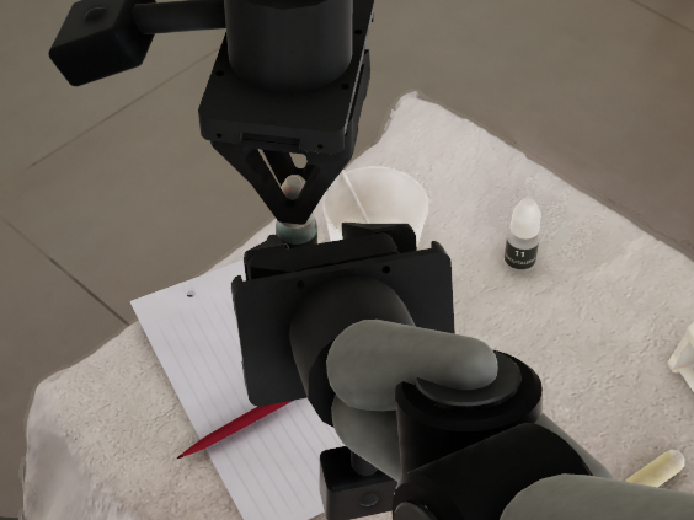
Compute the depth difference, the spot at column 583, row 210 minus the yellowish pipette seen at column 672, row 465. Measure in inches. -> 6.2
What is the depth value of the red pen seen at column 268, row 409, in inches? -> 30.4
Estimate depth: the spot at column 359, row 82. Measure in inches. -> 22.4
how far away is the spot at column 382, row 504 from the camera in this shot
Measure in inches. -> 24.7
